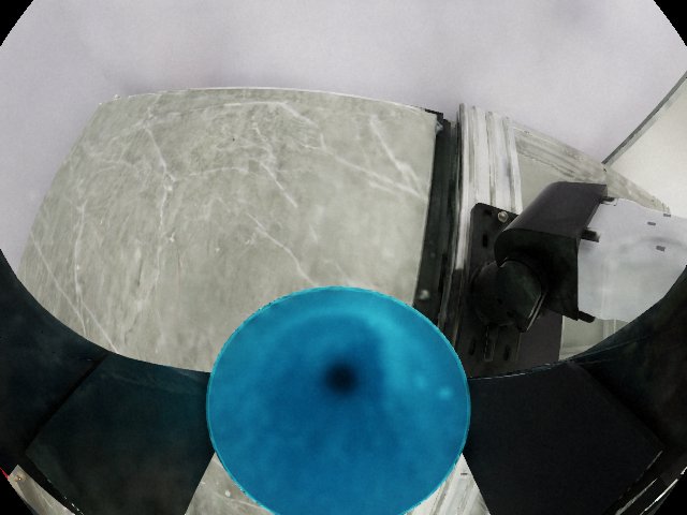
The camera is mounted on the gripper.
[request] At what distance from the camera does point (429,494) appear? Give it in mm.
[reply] 63
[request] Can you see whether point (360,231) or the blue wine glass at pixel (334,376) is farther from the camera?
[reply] point (360,231)
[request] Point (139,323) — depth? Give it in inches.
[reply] 10.0
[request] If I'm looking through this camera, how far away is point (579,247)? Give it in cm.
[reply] 10.7
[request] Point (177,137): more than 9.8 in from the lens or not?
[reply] Yes.
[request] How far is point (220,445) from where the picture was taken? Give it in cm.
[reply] 7.0
